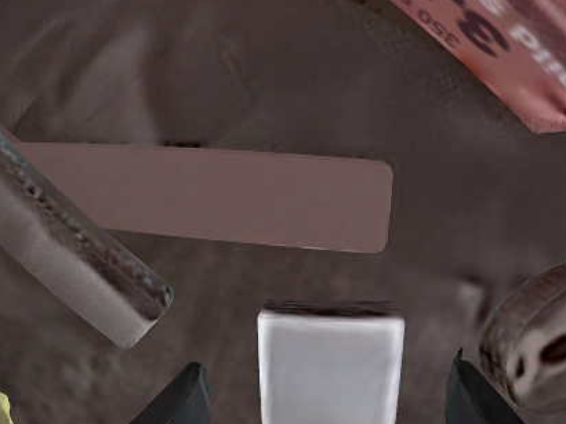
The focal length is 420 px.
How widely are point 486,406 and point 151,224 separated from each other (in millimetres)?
86

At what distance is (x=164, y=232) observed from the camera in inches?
4.03

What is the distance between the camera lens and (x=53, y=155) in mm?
103

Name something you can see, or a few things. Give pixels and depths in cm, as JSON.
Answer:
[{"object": "small rectangular bar", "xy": [134, 293], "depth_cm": 10.0}, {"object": "small white block", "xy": [323, 381], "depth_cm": 9.9}]

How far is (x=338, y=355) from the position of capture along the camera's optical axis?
0.318 ft

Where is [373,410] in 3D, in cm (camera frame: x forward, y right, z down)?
(9.8, 2.2, 5.1)

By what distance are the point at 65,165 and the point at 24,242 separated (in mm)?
23

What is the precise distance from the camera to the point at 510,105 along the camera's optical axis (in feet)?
0.309

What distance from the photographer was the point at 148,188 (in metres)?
0.101

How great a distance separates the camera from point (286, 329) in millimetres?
98

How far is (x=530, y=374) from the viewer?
0.295ft

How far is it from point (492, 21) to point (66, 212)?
104mm

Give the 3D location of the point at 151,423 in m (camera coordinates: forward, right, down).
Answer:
(0.073, -0.026, 0.041)

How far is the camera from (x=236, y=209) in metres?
0.099
